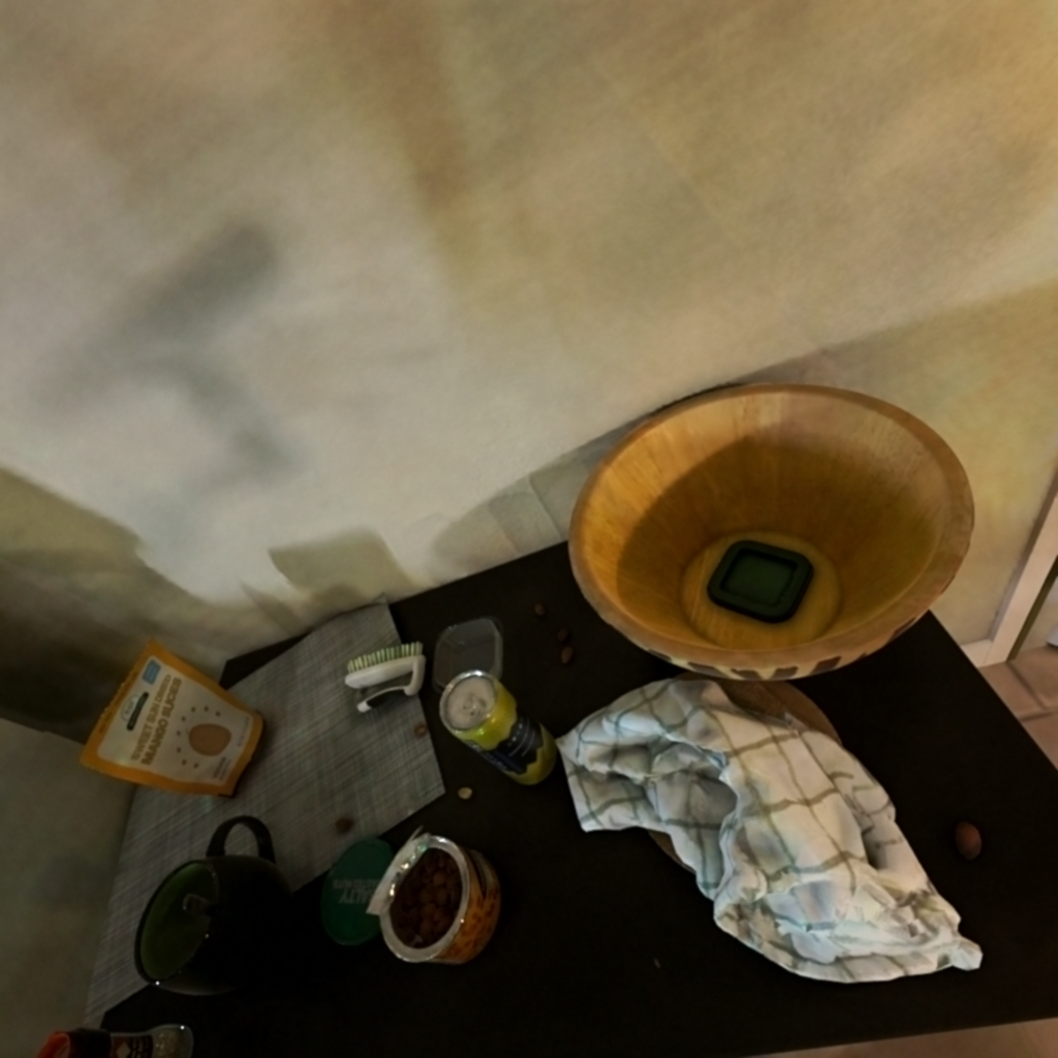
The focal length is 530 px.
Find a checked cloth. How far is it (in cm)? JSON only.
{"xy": [778, 865], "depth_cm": 34.2}
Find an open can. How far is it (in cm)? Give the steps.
Pixel: (485, 890)
Edge pixels: (382, 877), (493, 932)
Size in the image = √((493 - 382)² + (932 - 877)²) = 124 px
True size ≈ 10.6 cm
Depth = focal length × true size / size in the image = 530 × 10.6 / 124 = 45.3 cm
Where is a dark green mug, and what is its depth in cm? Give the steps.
Pixel: (162, 942)
Edge pixels: (173, 870), (266, 967)
Size in the image = √((266 - 173)² + (967 - 870)²) = 134 px
True size ≈ 12.3 cm
Depth = focal length × true size / size in the image = 530 × 12.3 / 134 = 48.6 cm
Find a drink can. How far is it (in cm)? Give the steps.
Pixel: (499, 729)
Edge pixels: (476, 751), (522, 705)
Size in the image = √((522 - 476)² + (751 - 705)²) = 65 px
True size ≈ 5.5 cm
Depth = focal length × true size / size in the image = 530 × 5.5 / 65 = 44.8 cm
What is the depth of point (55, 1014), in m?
0.602
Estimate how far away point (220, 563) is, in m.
0.698
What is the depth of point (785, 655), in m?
0.356
